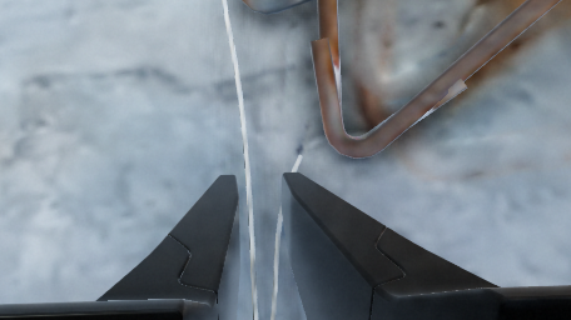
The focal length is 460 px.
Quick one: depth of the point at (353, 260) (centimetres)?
About 7.1 cm.
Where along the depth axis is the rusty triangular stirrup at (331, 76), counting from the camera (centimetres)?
About 13.0 cm.
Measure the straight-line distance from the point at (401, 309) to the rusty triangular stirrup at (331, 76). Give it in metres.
About 0.083 m.
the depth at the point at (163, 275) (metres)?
About 0.065 m.
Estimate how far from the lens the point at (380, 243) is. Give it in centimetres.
About 7.7 cm.
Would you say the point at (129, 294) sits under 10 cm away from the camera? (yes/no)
Yes.
